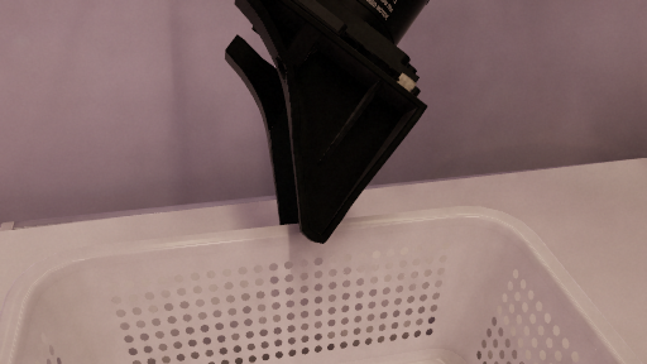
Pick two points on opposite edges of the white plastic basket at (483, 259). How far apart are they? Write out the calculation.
Real size ≈ 27.0 cm
Edges: (11, 285), (578, 285)
Size in the image = 578 − 11 = 567 px
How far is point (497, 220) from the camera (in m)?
0.344
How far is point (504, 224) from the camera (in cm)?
34.2
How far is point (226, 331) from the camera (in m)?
0.335
